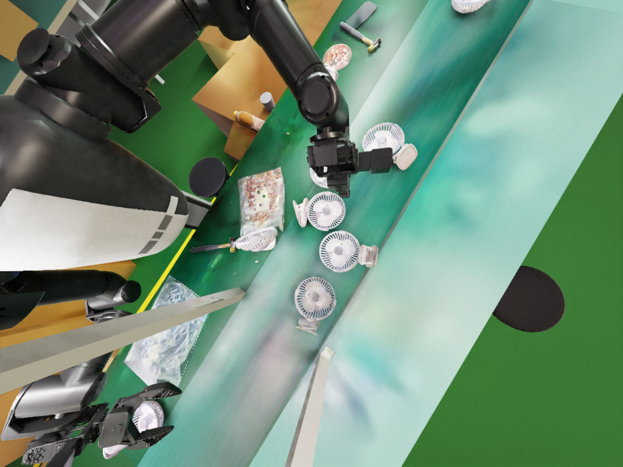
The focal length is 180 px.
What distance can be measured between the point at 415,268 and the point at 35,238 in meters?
0.94

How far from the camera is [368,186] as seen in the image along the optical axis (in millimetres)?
741

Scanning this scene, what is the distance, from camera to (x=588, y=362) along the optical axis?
3.599 feet

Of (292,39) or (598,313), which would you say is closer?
(292,39)

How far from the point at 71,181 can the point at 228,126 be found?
119.1 centimetres

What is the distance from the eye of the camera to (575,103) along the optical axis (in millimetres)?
641

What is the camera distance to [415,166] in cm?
71.6

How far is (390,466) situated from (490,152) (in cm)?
114.7

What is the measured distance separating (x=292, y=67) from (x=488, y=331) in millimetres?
1788

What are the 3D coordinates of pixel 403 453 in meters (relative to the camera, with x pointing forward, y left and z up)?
(0.593, -0.303, -0.725)

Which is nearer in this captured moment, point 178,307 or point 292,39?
point 292,39

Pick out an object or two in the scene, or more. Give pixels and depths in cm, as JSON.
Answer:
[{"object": "white fan", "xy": [339, 251], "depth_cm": 66.4}, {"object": "bottle", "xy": [252, 123], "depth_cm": 101.4}]

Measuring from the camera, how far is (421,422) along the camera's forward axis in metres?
0.59

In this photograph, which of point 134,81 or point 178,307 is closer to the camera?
point 134,81

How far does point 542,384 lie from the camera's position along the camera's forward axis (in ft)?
3.68

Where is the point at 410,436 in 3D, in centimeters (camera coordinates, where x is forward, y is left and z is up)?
(59.6, -32.7, -67.3)

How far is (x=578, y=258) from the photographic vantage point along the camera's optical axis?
1.18m

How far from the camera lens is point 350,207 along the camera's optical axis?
74.3 cm
